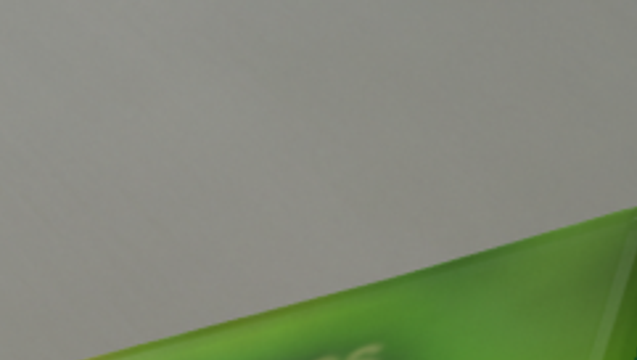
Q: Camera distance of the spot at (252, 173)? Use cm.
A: 66.5 cm
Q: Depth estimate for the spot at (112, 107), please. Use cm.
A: 70.5 cm
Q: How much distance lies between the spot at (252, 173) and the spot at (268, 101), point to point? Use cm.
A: 2.2 cm
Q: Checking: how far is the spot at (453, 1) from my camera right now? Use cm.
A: 69.0 cm
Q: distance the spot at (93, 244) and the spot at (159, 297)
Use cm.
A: 2.7 cm
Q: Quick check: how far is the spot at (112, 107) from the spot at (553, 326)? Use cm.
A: 24.4 cm
